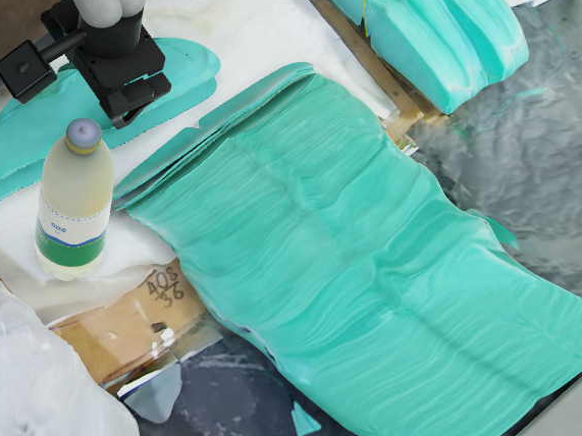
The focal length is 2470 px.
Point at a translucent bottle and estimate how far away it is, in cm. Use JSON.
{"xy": [77, 223], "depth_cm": 217.2}
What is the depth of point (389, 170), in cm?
232.0
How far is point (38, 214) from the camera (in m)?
2.213
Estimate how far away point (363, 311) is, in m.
2.245
